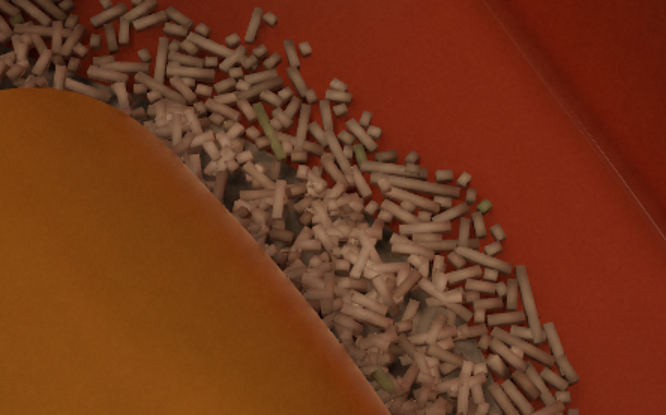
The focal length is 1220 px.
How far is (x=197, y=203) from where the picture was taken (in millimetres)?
163

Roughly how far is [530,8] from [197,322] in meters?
0.093

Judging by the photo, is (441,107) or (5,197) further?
(441,107)

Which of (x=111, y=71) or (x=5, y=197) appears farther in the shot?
(x=111, y=71)

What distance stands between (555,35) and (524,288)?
0.144 ft

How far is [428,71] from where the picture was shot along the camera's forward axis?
0.663 feet

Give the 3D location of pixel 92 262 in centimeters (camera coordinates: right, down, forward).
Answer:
(-2.8, 0.7, 14.4)

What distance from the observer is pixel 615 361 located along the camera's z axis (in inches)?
6.97

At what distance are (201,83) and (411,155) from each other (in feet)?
0.120

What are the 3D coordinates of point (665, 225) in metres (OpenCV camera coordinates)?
(0.052, 0.003, 0.187)

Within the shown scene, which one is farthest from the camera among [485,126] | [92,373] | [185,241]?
[485,126]

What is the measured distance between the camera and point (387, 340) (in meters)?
0.172

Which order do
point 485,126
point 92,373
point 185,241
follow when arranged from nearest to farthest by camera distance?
point 92,373 < point 185,241 < point 485,126

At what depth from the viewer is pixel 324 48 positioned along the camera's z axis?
204 millimetres

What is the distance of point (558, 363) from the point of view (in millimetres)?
175

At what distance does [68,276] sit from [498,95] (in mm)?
86

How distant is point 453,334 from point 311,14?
6.4 cm

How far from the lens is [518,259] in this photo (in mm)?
185

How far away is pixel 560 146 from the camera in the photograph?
7.69 inches

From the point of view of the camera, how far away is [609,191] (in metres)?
0.191

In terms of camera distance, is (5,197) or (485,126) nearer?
(5,197)

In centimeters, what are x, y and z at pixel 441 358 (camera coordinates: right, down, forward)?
(1.5, 2.2, 17.2)

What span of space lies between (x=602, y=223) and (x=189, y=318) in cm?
7.9
